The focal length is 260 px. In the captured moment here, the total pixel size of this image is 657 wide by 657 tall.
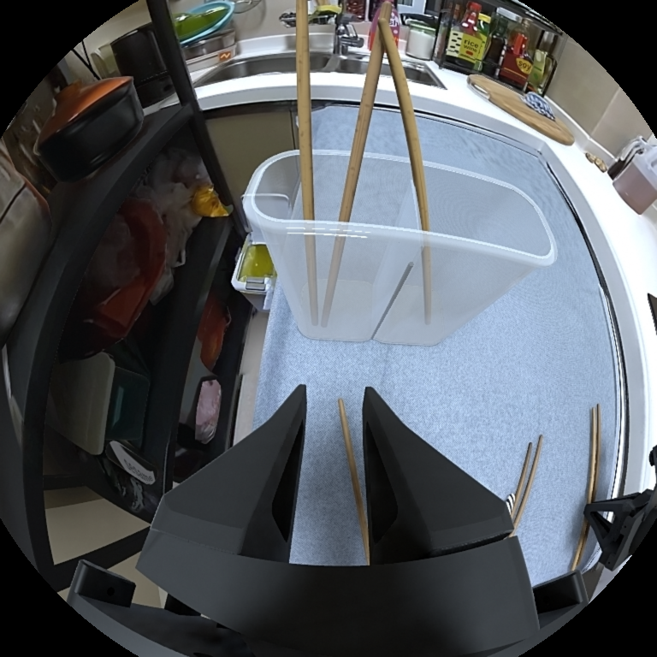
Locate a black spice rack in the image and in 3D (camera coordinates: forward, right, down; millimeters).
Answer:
(440, 63), at (478, 364, -864)

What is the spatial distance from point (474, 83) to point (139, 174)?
82.0cm

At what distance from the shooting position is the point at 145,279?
48.2 centimetres

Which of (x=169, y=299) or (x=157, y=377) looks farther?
(x=169, y=299)

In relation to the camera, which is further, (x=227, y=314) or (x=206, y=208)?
(x=227, y=314)

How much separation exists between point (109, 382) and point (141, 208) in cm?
40.8

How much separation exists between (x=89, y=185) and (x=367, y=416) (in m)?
0.580

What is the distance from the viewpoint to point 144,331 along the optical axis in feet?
1.994

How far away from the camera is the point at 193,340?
63.0 cm

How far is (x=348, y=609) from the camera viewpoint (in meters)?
0.023

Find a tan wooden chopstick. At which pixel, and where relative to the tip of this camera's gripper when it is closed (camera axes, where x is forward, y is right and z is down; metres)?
(346, 439), offset (0.097, 0.013, 0.064)

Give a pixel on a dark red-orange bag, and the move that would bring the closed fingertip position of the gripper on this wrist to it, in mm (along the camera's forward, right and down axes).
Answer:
(213, 347), offset (775, -421, 41)

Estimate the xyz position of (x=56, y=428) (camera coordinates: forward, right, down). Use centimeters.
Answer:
(32.9, -61.8, 22.7)

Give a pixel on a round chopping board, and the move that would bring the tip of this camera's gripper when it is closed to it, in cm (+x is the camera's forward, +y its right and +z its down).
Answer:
[502, 91], offset (29.3, 49.7, -71.0)

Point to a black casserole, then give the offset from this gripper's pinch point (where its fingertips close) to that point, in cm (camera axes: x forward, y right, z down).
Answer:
(97, 142), offset (12.7, -39.8, -34.8)

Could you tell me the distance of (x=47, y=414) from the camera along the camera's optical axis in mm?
336

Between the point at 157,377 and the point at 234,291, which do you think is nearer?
the point at 157,377

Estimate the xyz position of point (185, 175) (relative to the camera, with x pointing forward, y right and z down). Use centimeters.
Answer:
(57.8, -40.8, -43.5)

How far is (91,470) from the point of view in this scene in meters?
0.459

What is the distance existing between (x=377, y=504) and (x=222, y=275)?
119.7 cm

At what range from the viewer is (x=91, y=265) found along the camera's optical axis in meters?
0.397

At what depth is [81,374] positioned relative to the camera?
376mm
